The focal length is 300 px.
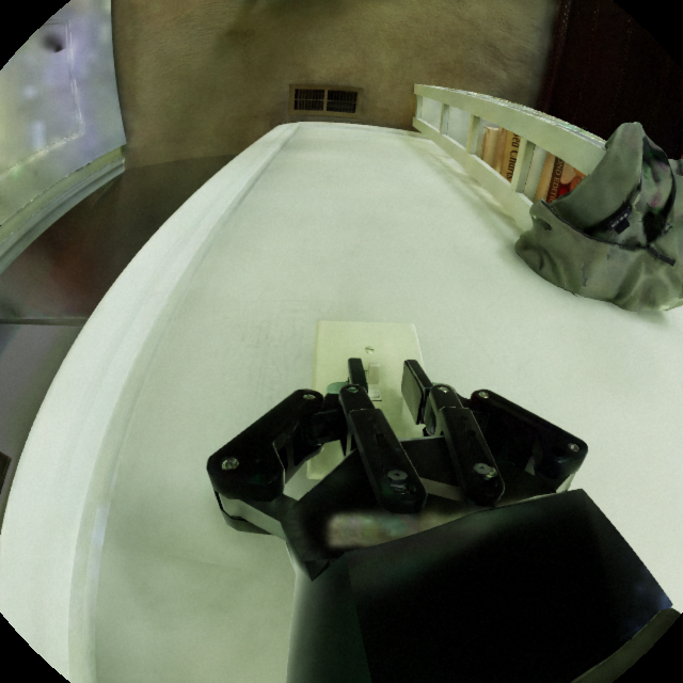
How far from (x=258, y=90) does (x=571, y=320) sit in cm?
125.0

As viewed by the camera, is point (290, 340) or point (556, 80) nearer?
point (290, 340)

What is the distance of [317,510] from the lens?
0.07 metres

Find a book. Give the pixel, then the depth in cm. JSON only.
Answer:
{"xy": [492, 131], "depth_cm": 48.4}

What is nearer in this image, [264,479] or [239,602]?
[264,479]

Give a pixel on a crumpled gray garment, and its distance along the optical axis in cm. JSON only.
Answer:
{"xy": [618, 217], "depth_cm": 21.0}

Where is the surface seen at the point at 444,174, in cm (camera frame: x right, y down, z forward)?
(23.9, -38.7, 59.4)

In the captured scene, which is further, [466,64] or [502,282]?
[466,64]

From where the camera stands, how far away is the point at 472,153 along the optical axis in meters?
0.55

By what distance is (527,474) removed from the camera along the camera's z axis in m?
0.08

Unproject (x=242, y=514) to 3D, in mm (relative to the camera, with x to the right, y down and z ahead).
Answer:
(-30, 53, 78)

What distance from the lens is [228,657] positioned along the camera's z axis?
0.263ft

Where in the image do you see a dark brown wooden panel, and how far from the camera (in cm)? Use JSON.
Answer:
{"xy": [586, 117], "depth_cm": 56.8}

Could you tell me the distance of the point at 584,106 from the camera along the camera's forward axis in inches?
21.84

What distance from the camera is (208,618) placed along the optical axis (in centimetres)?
9.4

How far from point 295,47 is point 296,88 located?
176mm

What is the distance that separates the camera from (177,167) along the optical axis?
1.05 metres

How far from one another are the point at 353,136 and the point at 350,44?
0.42 metres

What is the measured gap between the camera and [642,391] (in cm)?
20.8

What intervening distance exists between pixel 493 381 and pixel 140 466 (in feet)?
0.83
